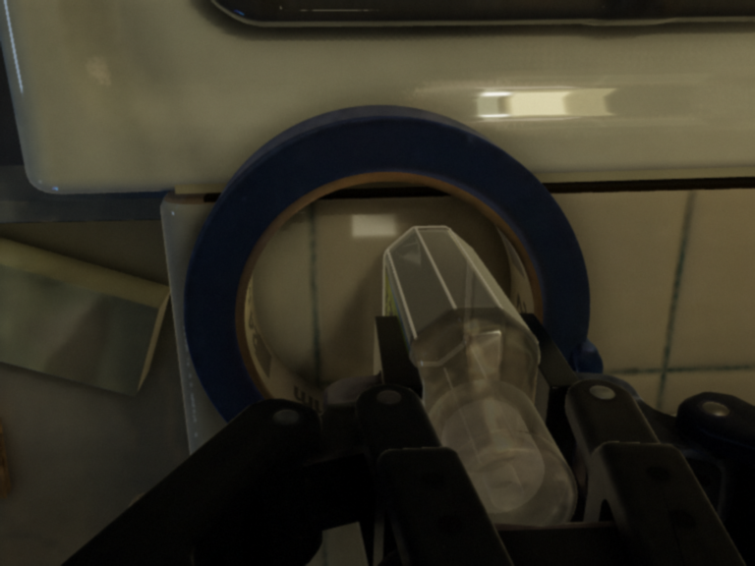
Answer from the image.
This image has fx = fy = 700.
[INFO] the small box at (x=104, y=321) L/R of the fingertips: left
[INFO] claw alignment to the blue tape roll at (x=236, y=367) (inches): left: 2.2, down: 0.4
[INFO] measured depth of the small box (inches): 14.5
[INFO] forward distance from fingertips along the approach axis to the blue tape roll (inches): 0.6
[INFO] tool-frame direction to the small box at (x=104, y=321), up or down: down
